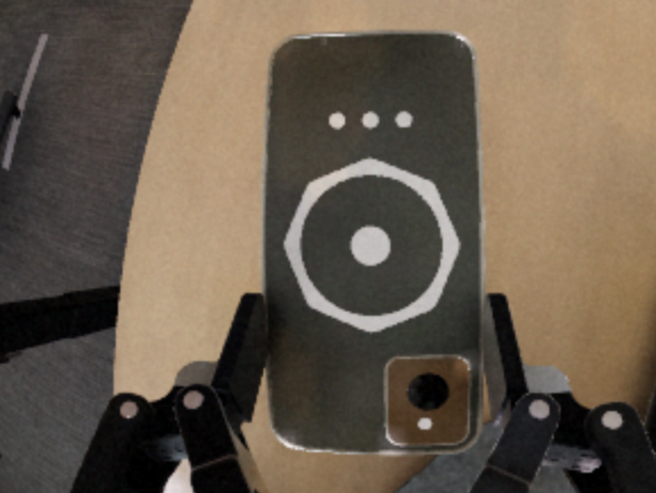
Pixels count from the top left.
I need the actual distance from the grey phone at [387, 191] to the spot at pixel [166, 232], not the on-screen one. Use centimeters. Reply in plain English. Straight-line distance, the grey phone at [387, 191] to the spot at pixel [166, 232]: 19.5 cm.
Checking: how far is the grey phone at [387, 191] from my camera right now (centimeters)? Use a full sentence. The image puts the grey phone at [387, 191] at a depth of 13.2 cm.
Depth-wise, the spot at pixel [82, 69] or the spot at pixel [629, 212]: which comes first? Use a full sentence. Depth-wise, of the spot at pixel [82, 69] and the spot at pixel [629, 212], the nearer is the spot at pixel [629, 212].
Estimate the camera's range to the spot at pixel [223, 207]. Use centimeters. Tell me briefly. The depth of the spot at pixel [223, 207] is 26.9 cm.
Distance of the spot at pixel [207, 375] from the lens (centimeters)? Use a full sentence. Seen from the camera, the spot at pixel [207, 375] lies at a depth of 11.5 cm.
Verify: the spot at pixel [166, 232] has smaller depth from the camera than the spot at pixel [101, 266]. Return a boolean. true
